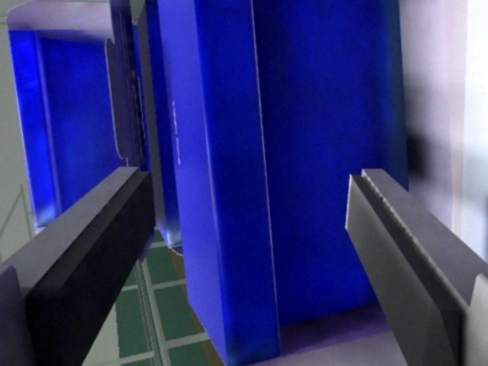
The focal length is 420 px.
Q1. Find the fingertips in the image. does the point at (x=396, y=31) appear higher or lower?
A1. higher

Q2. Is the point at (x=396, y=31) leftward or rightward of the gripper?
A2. right

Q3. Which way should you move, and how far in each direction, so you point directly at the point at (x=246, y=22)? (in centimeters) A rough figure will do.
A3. 0 centimetres to the left; 4 centimetres up

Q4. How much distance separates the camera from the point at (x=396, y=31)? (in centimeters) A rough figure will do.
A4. about 13 centimetres

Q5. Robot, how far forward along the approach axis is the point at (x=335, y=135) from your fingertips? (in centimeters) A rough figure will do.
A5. about 4 centimetres

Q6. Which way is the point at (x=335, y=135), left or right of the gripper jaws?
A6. right

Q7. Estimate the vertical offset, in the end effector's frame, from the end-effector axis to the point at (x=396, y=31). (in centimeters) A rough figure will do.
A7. 3 centimetres up

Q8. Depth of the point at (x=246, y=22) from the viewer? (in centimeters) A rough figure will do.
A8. about 10 centimetres

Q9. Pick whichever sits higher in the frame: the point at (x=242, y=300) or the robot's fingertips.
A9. the robot's fingertips

